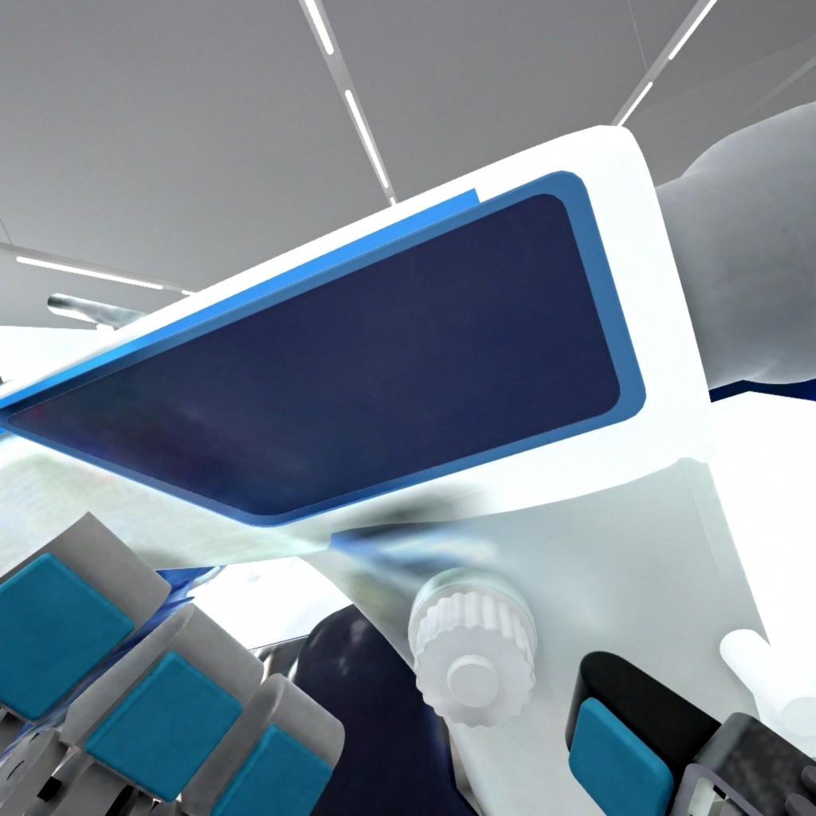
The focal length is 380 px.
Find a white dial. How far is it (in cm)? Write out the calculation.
Location: (462, 613)
Opposite edges: (410, 647), (536, 647)
Apparent size = 536 - 410 = 126 px
True size ≈ 3.7 cm
Depth = focal length × true size / apparent size = 380 × 3.7 / 126 = 11.2 cm
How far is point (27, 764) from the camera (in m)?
0.07
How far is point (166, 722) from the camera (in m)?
0.08
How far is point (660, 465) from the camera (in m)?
0.11
